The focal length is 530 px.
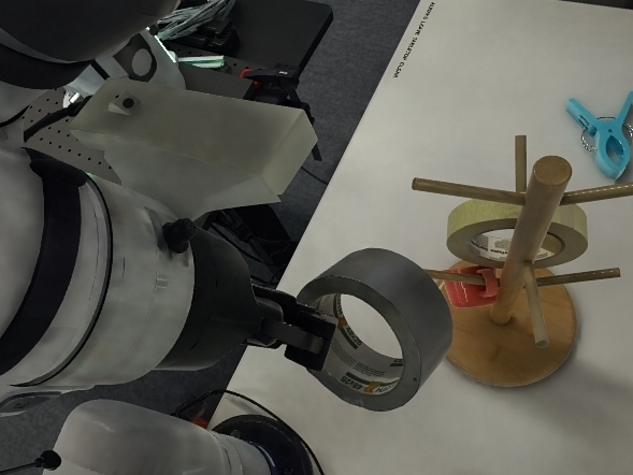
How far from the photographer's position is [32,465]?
0.192m

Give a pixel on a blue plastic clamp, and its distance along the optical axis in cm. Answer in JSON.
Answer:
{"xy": [608, 131], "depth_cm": 70.8}

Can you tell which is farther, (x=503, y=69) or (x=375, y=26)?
(x=375, y=26)

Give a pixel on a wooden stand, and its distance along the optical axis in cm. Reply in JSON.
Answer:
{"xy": [535, 320], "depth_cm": 40.3}

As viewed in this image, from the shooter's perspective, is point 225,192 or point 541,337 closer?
point 225,192

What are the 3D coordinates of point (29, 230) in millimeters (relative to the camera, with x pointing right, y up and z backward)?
(-92, 2, -164)

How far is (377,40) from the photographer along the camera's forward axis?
183.2 cm

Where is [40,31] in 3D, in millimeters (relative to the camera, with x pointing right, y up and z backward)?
(-81, 61, -152)

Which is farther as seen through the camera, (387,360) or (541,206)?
(387,360)

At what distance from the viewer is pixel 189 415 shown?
2.156 feet

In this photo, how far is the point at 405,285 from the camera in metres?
0.343

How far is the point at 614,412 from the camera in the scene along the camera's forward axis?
0.592m

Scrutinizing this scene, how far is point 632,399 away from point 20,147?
63.7 centimetres

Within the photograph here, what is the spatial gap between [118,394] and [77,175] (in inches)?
58.26

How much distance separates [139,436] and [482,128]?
62.2cm

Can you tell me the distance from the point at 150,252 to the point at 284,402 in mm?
507

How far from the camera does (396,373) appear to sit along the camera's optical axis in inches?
14.95

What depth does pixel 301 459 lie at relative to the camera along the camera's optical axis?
621 millimetres

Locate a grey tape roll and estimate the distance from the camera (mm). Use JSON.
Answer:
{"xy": [401, 284], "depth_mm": 342}

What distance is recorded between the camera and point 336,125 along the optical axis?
172.5cm
